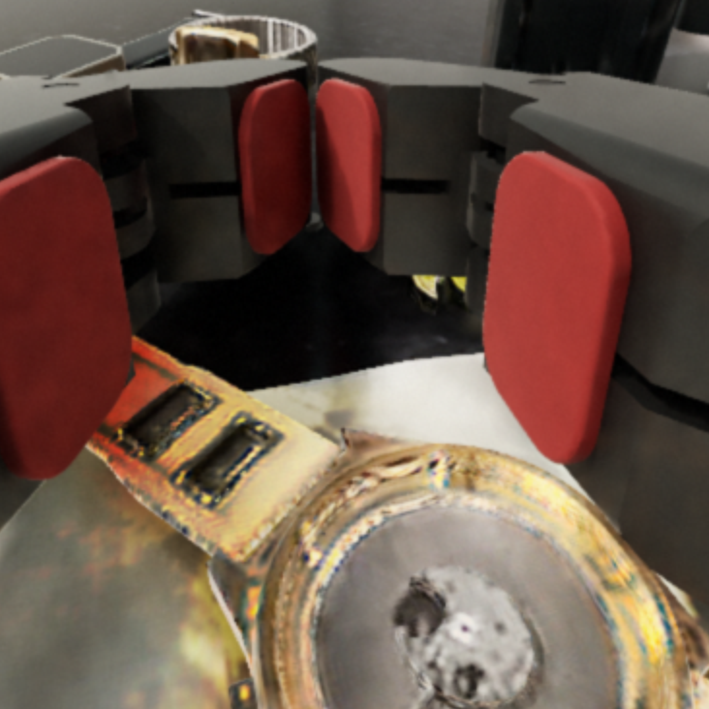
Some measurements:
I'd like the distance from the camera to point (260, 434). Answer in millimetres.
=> Roughly 101 mm from the viewpoint.
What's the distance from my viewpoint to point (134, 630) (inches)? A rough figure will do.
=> 4 in, roughly.
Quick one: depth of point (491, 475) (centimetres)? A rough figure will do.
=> 10 cm.
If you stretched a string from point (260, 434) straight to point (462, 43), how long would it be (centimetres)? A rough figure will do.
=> approx 25 cm
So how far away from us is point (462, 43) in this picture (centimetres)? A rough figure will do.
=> Approximately 28 cm.
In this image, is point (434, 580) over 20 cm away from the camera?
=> no
